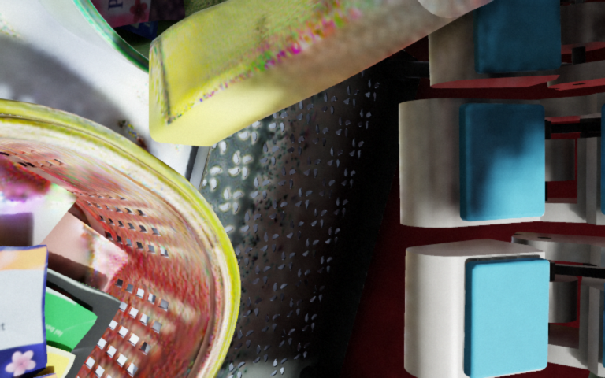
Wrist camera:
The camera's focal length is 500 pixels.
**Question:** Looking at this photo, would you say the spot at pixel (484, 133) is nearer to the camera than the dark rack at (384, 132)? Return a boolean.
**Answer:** true

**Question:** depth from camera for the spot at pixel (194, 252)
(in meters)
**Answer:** 0.260 meters

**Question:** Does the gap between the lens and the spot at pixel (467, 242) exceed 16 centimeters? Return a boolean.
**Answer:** false

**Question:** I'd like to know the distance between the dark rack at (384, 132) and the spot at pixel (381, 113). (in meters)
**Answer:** 0.019 meters

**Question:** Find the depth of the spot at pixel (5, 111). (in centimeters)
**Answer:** 17.9 centimeters

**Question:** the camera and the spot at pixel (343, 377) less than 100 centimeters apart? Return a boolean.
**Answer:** true

